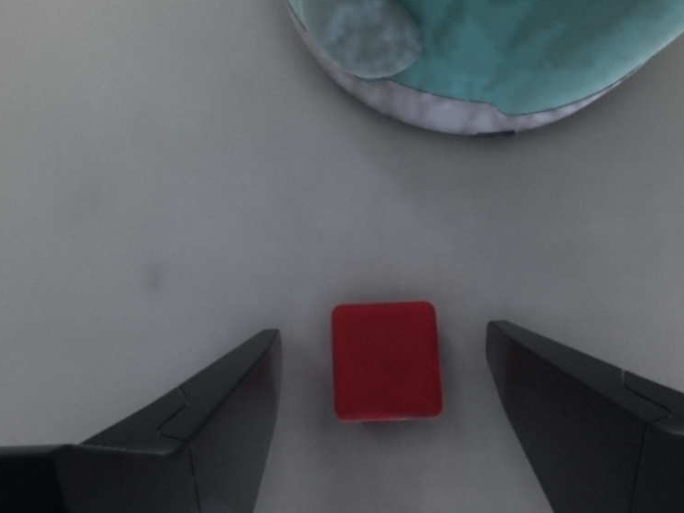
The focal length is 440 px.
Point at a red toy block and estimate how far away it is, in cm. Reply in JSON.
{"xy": [365, 372], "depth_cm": 10.0}
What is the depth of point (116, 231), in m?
0.135
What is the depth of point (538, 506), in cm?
11.8
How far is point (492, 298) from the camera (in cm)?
12.9
